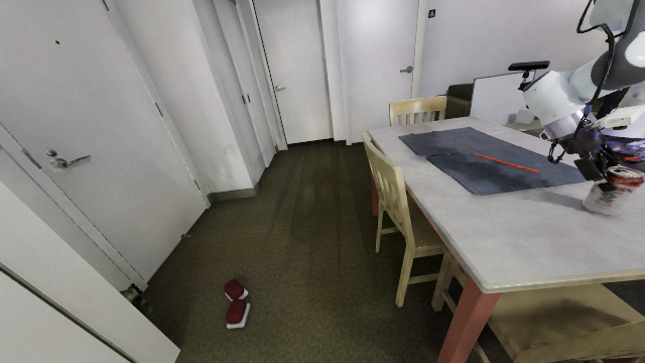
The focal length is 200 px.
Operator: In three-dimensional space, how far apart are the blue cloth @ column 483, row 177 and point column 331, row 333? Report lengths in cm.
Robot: 102.2 centimetres
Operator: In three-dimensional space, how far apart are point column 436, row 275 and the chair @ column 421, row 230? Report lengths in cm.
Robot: 27.2 centimetres
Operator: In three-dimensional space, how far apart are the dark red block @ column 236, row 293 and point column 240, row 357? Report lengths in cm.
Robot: 31.3 centimetres
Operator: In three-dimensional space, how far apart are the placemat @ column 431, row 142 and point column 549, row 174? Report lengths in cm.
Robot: 48.3 centimetres
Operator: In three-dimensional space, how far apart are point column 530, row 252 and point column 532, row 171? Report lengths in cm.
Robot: 45.1 centimetres
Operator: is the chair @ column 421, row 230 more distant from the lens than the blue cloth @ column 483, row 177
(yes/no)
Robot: yes
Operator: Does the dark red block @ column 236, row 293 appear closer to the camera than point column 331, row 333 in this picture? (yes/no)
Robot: no
